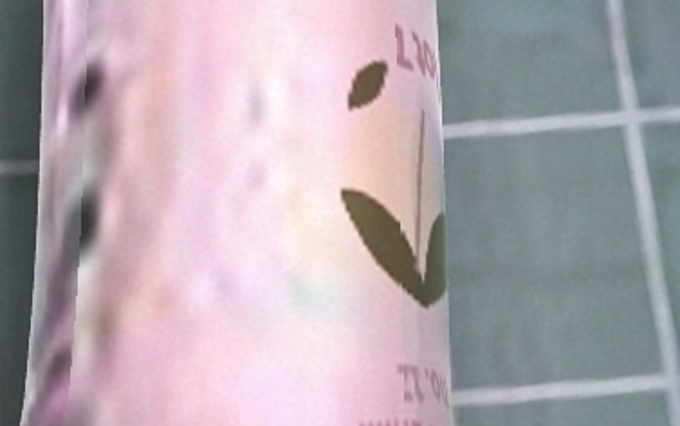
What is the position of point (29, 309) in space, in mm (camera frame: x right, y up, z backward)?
(-54, -17, -230)

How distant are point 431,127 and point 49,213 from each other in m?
0.055

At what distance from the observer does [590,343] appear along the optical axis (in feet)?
0.771

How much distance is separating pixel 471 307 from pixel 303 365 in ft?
0.240

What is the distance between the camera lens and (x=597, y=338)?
0.235m

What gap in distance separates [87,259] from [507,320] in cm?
8.7

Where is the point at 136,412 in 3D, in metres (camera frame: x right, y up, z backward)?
(-0.025, -0.025, -0.166)

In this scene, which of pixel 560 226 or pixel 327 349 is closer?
pixel 327 349

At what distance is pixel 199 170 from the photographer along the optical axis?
172mm

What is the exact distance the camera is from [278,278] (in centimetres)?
16.9

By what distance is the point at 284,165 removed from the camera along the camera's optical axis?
17.3cm

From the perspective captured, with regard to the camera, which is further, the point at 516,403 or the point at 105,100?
the point at 516,403

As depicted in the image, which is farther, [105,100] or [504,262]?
[504,262]

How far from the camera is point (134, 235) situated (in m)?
0.172

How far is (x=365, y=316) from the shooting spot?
0.568 feet

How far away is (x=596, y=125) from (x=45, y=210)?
0.344 ft

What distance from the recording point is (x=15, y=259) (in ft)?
0.761

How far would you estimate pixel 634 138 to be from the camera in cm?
24.4

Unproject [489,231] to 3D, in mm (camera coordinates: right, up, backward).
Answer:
(26, -3, -239)

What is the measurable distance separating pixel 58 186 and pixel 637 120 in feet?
0.364

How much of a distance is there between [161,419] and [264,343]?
0.62 inches
